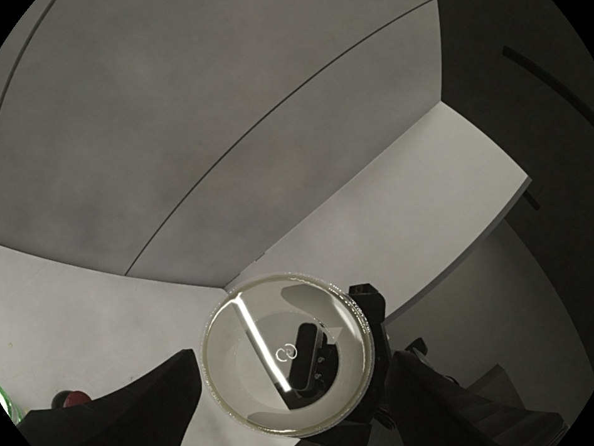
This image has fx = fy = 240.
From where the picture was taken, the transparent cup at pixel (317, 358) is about sixty-two millimetres away.
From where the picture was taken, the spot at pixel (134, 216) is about three hundred ninety-seven millimetres away.
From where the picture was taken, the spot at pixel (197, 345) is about five hundred forty-two millimetres away.
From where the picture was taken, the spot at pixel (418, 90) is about five hundred sixty millimetres away.
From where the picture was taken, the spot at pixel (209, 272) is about seven hundred seven millimetres away.
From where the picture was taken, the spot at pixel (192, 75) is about two hundred seventy-seven millimetres away.
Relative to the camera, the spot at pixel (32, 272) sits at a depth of two hundred fifty-five millimetres.
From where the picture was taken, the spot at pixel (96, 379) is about two hundred fifty-eight millimetres away.
